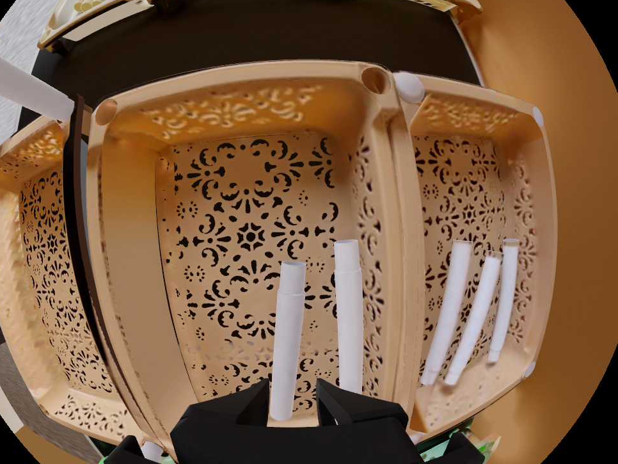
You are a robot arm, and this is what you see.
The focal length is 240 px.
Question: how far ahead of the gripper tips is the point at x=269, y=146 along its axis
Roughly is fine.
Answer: 1 inch or so.

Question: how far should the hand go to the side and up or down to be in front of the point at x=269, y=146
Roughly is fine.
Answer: Go 1 inch left and 6 inches up.

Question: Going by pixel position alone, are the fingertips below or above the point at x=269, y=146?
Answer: In the image, the fingertips are below the point at x=269, y=146.

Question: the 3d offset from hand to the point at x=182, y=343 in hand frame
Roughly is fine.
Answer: The move is 3 inches left, 0 inches up and 2 inches forward.

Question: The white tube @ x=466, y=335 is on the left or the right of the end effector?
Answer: For the white tube @ x=466, y=335, it's right.

